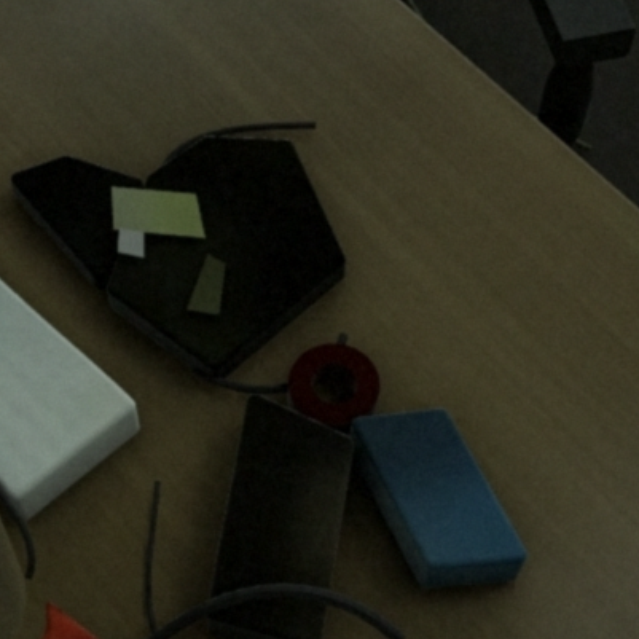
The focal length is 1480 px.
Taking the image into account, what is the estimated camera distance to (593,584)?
73.6 centimetres

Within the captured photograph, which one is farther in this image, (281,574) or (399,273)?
(399,273)

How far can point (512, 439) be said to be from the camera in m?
0.775

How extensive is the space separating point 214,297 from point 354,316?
0.263 ft

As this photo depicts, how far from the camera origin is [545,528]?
75.0 cm

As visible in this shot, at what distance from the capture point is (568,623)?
726mm

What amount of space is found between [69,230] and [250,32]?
0.608 feet

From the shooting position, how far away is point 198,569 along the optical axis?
733 millimetres

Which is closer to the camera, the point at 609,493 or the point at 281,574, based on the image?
the point at 281,574

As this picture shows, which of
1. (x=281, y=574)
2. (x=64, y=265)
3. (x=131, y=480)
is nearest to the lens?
(x=281, y=574)

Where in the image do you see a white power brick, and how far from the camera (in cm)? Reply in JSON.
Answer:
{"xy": [0, 407], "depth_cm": 73.6}

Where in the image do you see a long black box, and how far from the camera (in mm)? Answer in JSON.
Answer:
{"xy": [289, 445], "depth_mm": 734}

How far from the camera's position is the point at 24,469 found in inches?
28.52

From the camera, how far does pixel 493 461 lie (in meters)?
0.768

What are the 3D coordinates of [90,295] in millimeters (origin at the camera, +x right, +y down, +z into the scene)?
(-126, -13, 809)

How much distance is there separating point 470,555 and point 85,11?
422 millimetres

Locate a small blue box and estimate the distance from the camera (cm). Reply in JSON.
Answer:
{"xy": [410, 493], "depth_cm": 72.4}

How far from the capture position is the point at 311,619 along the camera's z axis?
692mm

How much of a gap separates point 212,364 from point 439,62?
0.839 feet

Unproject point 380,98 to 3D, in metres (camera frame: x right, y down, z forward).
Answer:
(0.036, -0.132, 0.884)
